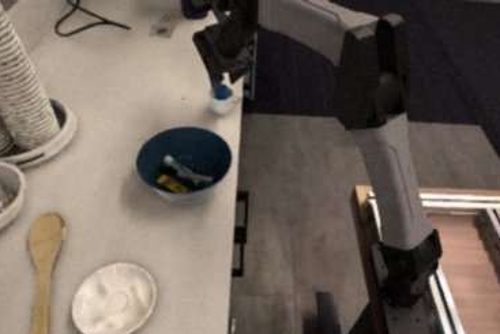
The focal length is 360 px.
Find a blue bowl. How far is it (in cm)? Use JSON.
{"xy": [190, 150], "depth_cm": 75.7}
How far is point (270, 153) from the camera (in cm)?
202.3
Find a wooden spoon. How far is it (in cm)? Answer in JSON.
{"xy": [48, 247], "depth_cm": 61.0}
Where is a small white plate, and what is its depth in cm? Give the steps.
Location: (112, 286)
Opposite edges: (72, 301), (155, 301)
Apparent size = 155 - 72 = 83 px
True size ~ 12.3 cm
Depth = focal length * true size / apparent size = 360 * 12.3 / 83 = 53.3 cm
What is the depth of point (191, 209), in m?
0.68
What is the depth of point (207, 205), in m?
0.69
